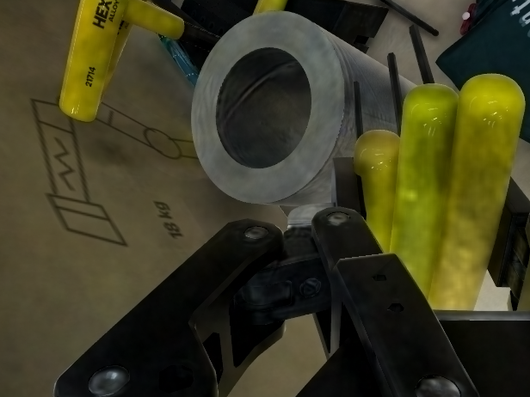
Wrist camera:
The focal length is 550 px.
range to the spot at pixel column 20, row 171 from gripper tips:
209 mm
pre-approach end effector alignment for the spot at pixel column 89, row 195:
left 152 mm / down 64 mm
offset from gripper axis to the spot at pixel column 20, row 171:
left 177 mm / down 42 mm
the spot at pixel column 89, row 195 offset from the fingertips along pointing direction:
119 mm
